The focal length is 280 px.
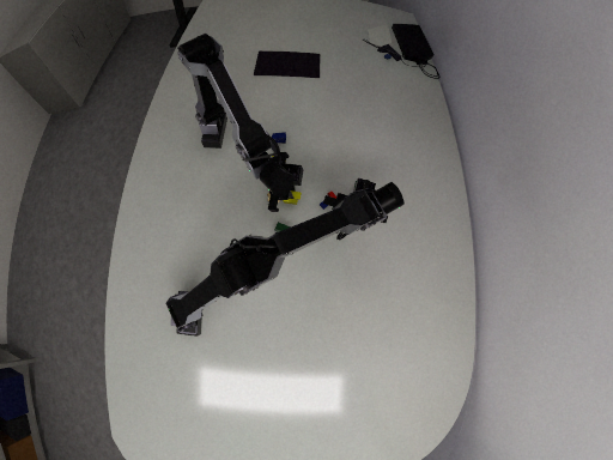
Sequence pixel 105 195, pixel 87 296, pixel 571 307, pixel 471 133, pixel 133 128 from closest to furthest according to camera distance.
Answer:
pixel 571 307 < pixel 471 133 < pixel 87 296 < pixel 105 195 < pixel 133 128

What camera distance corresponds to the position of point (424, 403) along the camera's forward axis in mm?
729

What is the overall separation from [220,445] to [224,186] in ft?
2.678

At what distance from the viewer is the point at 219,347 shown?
0.714 m

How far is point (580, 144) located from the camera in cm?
41.1

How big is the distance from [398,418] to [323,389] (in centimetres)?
28.0

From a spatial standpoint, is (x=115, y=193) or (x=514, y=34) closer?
(x=514, y=34)

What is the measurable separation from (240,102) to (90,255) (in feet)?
5.236

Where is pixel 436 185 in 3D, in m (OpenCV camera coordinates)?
(0.469, -0.162, 0.912)

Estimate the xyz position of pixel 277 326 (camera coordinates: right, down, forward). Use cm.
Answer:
(-8.3, 27.4, 74.8)

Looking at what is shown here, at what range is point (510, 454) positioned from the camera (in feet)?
1.543

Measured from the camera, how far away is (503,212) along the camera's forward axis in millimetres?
725

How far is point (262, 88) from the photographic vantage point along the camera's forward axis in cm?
93.1

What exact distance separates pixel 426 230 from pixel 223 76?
29.81 inches

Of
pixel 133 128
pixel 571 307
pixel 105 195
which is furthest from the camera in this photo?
pixel 133 128

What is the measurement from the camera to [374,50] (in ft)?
3.448

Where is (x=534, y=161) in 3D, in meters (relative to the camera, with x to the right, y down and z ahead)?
(0.650, -0.196, 0.580)

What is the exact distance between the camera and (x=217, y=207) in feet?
2.652

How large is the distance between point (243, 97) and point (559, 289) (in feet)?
3.817

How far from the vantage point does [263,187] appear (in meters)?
0.839

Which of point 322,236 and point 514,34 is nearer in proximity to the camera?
point 322,236

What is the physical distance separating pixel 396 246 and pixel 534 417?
70.2 centimetres

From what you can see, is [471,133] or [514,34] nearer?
[514,34]
